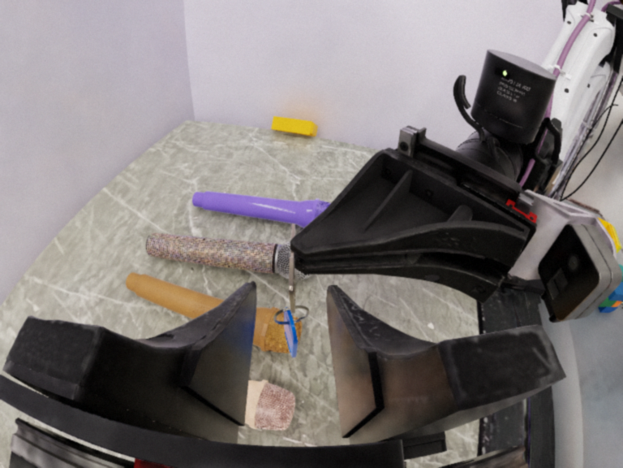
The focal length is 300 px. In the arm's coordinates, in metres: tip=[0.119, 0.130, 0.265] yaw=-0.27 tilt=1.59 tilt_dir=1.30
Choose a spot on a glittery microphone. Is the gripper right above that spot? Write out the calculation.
Glittery microphone: at (236, 257)
Where the gripper would land: (289, 389)
Gap right in the picture ≈ -0.069 m
Gap up in the picture ≈ 0.151 m
Picture right, in the arm's axes = (cos(yaw), sin(yaw)) = (cos(-0.27), sin(-0.27)) = (0.964, -0.267)
Picture up, in the arm's axes = (-sin(yaw), cos(yaw)) = (0.267, 0.964)
Move = gap right × picture right + gap up × picture up = -0.069 × (0.964, -0.267) + 0.151 × (0.267, 0.964) = (-0.026, 0.164) m
New position = tip + move = (0.119, 0.130) + (-0.026, 0.164) = (0.093, 0.294) m
Distance to move = √((-0.026)² + 0.164²) = 0.166 m
Lined up (within 0.02 m)? 0.166 ≥ 0.02, so no
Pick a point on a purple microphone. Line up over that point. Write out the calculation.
Purple microphone: at (263, 210)
Where the gripper would land: (289, 389)
Gap right in the picture ≈ -0.044 m
Gap up in the picture ≈ 0.248 m
Picture right, in the arm's axes = (cos(yaw), sin(yaw)) = (cos(-0.27), sin(-0.27)) = (0.964, -0.267)
Picture up, in the arm's axes = (-sin(yaw), cos(yaw)) = (0.267, 0.964)
Move = gap right × picture right + gap up × picture up = -0.044 × (0.964, -0.267) + 0.248 × (0.267, 0.964) = (0.024, 0.251) m
New position = tip + move = (0.119, 0.130) + (0.024, 0.251) = (0.143, 0.381) m
Distance to move = √(0.024² + 0.251²) = 0.252 m
Already lined up (within 0.02 m)? 0.252 ≥ 0.02, so no
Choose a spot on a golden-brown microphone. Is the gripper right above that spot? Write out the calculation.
Golden-brown microphone: at (143, 287)
Where the gripper would land: (289, 389)
Gap right in the picture ≈ -0.184 m
Gap up in the picture ≈ 0.101 m
Picture right, in the arm's axes = (cos(yaw), sin(yaw)) = (cos(-0.27), sin(-0.27)) = (0.964, -0.267)
Picture up, in the arm's axes = (-sin(yaw), cos(yaw)) = (0.267, 0.964)
Move = gap right × picture right + gap up × picture up = -0.184 × (0.964, -0.267) + 0.101 × (0.267, 0.964) = (-0.150, 0.146) m
New position = tip + move = (0.119, 0.130) + (-0.150, 0.146) = (-0.031, 0.276) m
Distance to move = √((-0.150)² + 0.146²) = 0.209 m
Lined up (within 0.02 m)? 0.209 ≥ 0.02, so no
